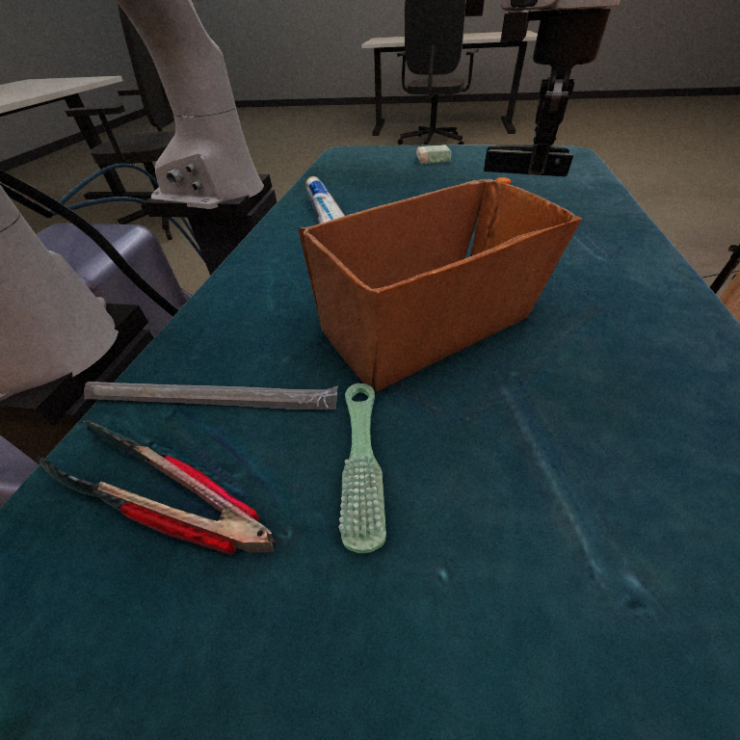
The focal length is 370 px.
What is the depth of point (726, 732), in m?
0.198
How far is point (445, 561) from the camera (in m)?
0.264
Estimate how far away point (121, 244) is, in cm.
59.7
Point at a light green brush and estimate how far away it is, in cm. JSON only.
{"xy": [362, 533], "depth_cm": 26.6}
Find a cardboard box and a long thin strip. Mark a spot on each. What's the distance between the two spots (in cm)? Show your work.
Cardboard box: at (377, 314), depth ≈ 29.5 cm
Long thin strip: at (162, 391), depth ≈ 37.9 cm
Offset in the image plane ≈ 23.1 cm
Depth offset = 37.9 − 29.5 = 8.4 cm
Straight-line distance = √(offset in the image plane² + depth offset²) = √(23.1² + 8.4²) = 24.6 cm
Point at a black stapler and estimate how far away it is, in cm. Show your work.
Pixel: (507, 164)
Edge pixels: (485, 156), (530, 159)
Span in pixels = √((530 − 485)² + (159 − 156)²) = 45 px
True span ≈ 6.4 cm
Depth = focal length × true span ÷ span in pixels = 370 × 6.4 ÷ 45 = 52.6 cm
